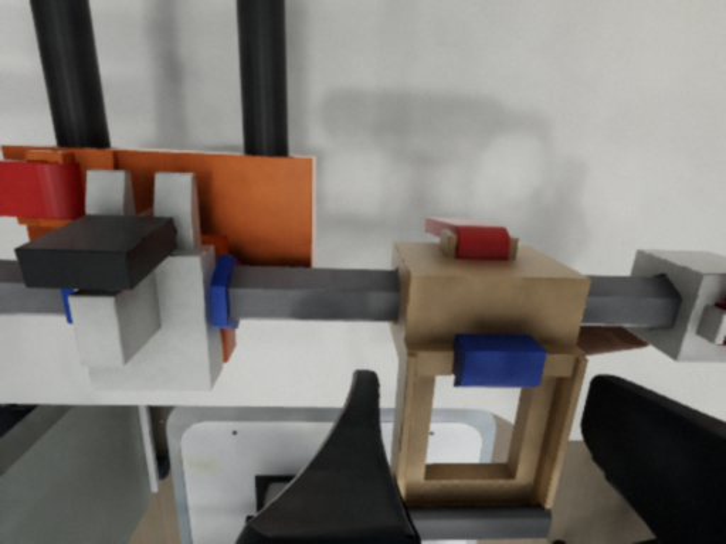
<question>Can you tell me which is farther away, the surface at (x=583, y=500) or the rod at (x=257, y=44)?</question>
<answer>Probably the surface at (x=583, y=500).</answer>
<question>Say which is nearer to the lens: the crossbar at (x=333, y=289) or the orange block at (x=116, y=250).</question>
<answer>The orange block is nearer the lens.</answer>
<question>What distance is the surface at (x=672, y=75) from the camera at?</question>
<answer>The surface at (x=672, y=75) sits about 209 mm away.</answer>
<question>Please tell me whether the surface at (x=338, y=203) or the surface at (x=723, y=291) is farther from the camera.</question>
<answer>The surface at (x=338, y=203) is the more distant one.</answer>
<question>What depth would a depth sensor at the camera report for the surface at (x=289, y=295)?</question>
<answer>I'd estimate 120 mm.</answer>
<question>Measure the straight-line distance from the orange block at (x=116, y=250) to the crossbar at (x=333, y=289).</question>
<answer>Straight line: 58 mm.</answer>
